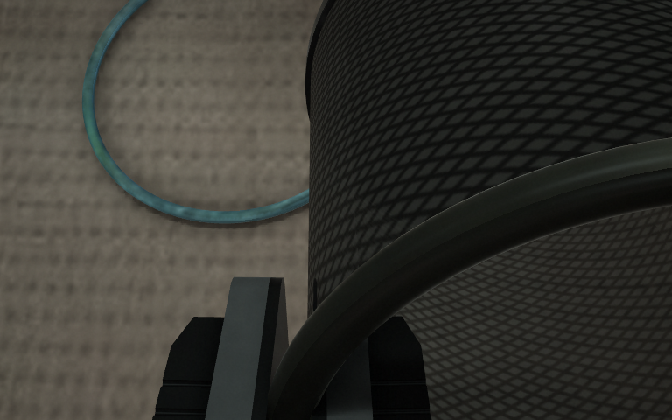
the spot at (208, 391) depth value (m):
0.084
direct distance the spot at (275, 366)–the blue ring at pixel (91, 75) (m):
0.248
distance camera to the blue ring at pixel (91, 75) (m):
0.302
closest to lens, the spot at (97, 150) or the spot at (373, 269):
spot at (373, 269)
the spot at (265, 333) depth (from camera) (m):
0.086
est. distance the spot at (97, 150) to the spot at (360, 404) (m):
0.238
